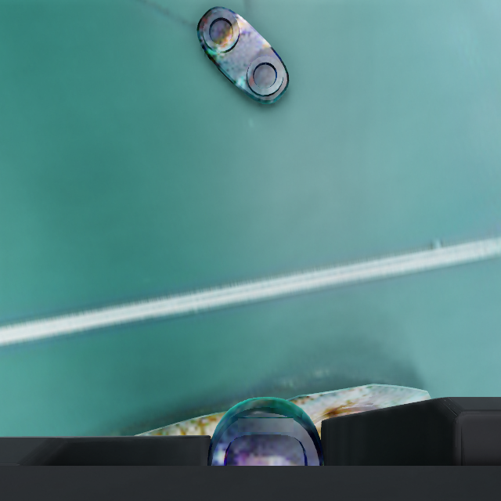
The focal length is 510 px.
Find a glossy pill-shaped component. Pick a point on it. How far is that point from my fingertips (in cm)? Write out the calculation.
Where the fingertips would meet: at (266, 459), depth ≈ 11.1 cm
Glossy pill-shaped component: at (271, 82), depth ≈ 16.5 cm
Forward = object depth - fingertip depth = 16.5 - 11.1 = 5.4 cm
Right of the fingertips ≈ 0.1 cm
Down from the fingertips ≈ -9.9 cm
Total distance = √(forward² + right² + down²) = √(5.4² + 0.1² + (-9.9)²) = 11.3 cm
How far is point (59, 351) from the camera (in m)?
0.18
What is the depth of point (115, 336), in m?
0.18
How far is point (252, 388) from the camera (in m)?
0.18
